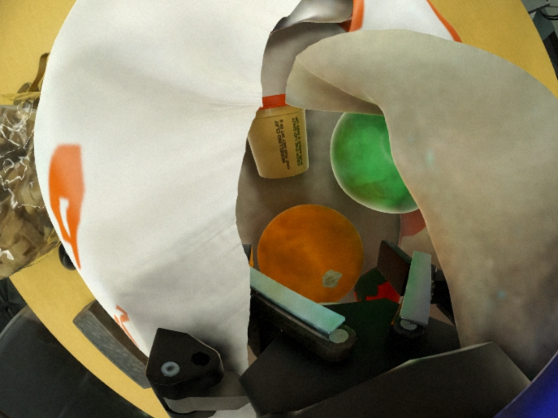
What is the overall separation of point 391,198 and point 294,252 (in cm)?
6.4

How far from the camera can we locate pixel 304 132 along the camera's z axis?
0.519ft

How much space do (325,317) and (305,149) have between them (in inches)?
4.67

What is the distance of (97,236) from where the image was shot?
61mm

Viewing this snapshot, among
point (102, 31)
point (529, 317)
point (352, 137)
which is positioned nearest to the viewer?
point (529, 317)

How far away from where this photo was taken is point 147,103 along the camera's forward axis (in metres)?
0.058

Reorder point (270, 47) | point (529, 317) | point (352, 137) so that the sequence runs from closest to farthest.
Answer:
point (529, 317) < point (352, 137) < point (270, 47)

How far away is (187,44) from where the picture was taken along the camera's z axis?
0.232ft

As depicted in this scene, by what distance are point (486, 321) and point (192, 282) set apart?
82mm

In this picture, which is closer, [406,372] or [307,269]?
[406,372]

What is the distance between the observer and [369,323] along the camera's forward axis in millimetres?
79

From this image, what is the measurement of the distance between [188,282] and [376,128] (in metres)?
0.115

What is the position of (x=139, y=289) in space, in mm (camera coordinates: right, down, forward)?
(-45, 26, 69)

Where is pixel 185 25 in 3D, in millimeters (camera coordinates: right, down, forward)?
(-35, -68, 69)

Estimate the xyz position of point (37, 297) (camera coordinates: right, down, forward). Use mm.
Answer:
(-347, 130, 217)

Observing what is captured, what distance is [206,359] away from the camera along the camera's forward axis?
64 mm

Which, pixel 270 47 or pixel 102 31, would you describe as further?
pixel 270 47

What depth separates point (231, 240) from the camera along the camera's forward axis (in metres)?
0.076

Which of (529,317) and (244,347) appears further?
(244,347)

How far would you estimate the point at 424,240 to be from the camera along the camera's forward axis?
0.172 meters

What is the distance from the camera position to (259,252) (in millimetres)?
167

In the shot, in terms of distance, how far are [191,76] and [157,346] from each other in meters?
0.088

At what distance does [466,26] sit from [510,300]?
30.8 centimetres
